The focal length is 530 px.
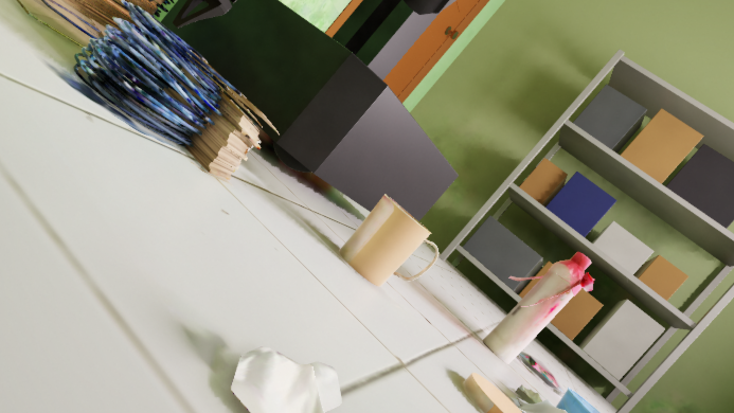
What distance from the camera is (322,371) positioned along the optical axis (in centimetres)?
29.0

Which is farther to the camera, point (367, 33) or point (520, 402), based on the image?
point (367, 33)

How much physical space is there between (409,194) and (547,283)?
1.286ft

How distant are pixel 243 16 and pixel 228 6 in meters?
0.282

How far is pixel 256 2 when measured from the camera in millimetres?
1076

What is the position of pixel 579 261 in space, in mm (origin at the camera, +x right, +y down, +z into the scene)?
(400, 102, 1002)

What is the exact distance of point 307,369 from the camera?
10.23 inches

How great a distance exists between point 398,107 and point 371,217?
1.240 ft

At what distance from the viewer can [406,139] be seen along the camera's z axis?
110.7 cm

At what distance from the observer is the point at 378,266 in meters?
0.695

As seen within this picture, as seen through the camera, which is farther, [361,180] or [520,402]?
[361,180]

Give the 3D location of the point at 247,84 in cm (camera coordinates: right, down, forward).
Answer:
(-22.8, -23.3, 102.1)

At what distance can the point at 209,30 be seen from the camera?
1.112 m

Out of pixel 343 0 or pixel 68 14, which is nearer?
pixel 68 14

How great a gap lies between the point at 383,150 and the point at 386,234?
1.370 feet

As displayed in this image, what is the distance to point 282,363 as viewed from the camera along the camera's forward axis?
0.853 feet

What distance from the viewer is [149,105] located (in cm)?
52.8
